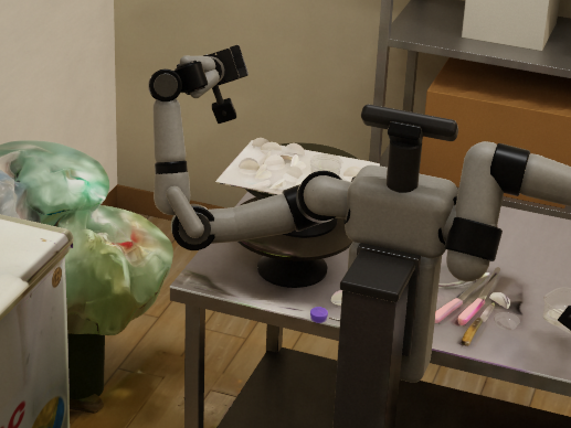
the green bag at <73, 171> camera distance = 373 cm
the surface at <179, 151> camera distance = 268 cm
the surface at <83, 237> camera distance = 371 cm
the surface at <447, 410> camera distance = 381 cm
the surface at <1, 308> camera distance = 307 cm
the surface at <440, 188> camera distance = 256 cm
